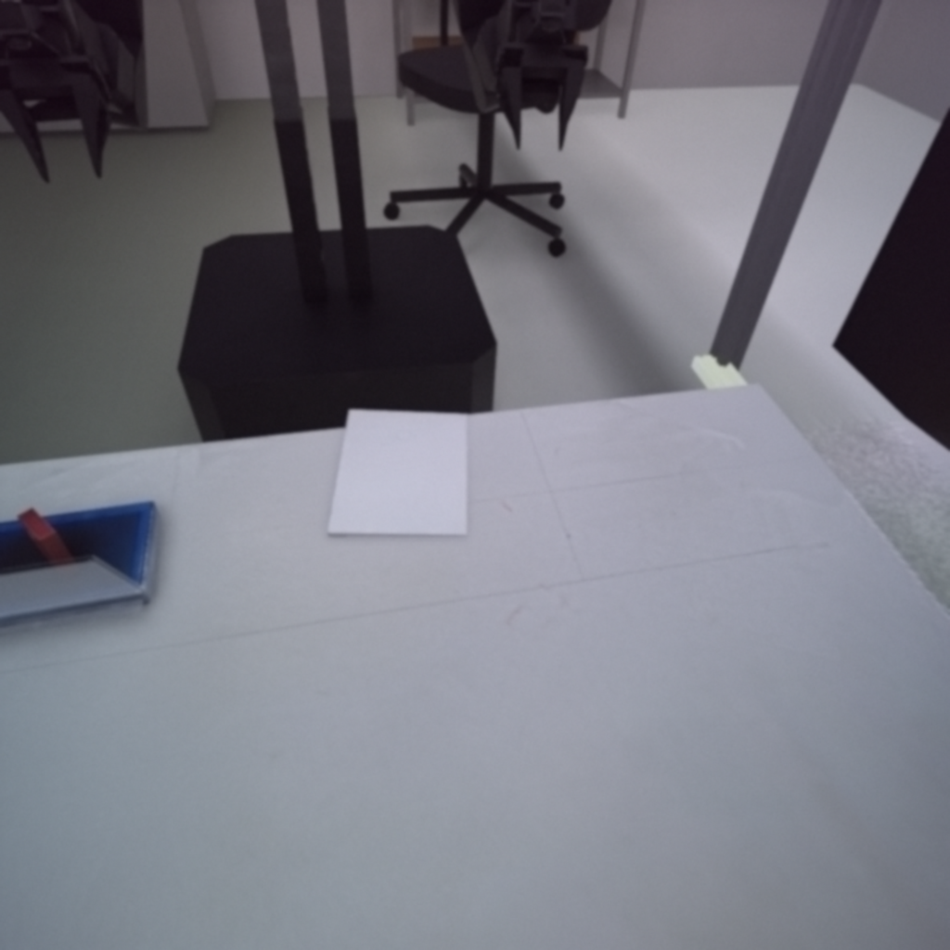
Planning a pinch grasp on the white paper card seen at 411,481: how wide is it? (in m) Answer in JSON. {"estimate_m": 0.107}
In this picture, how far from the camera is the white paper card seen at 411,481? (in m) Answer in JSON. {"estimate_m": 0.542}
